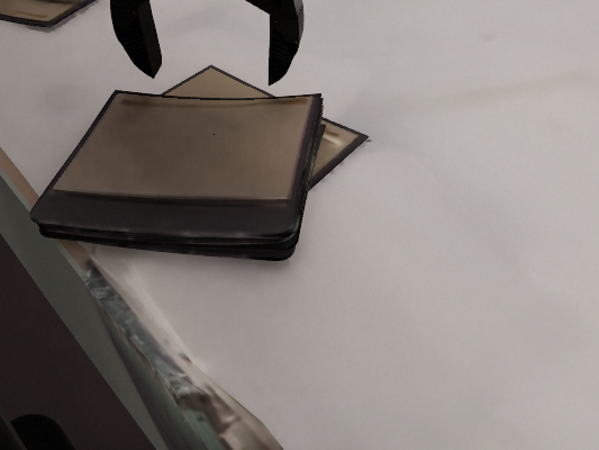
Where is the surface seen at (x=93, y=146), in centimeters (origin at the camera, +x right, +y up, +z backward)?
(-16.1, 6.1, -52.6)

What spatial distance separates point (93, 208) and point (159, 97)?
13.6 cm

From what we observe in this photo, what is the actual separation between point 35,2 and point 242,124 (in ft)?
1.191

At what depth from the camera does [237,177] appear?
483 millimetres

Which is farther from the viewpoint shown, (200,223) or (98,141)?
(98,141)

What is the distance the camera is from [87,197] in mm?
487

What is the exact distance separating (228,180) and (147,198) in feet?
0.194

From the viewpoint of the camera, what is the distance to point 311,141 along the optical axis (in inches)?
20.40

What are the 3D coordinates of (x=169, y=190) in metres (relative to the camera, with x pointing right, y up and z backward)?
(-0.094, 0.025, -0.484)

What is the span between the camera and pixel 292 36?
51.3cm

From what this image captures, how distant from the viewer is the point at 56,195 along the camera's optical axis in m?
0.488

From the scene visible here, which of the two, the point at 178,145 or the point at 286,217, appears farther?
the point at 178,145

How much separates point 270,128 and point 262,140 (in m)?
0.015

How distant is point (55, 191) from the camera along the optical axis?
1.610ft

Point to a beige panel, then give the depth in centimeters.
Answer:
[171,167], 50.2 centimeters

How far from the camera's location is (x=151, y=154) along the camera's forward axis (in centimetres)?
51.5

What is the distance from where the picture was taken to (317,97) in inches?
21.44

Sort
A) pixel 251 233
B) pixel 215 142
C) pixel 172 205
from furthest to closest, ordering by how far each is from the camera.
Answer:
pixel 215 142 > pixel 172 205 > pixel 251 233
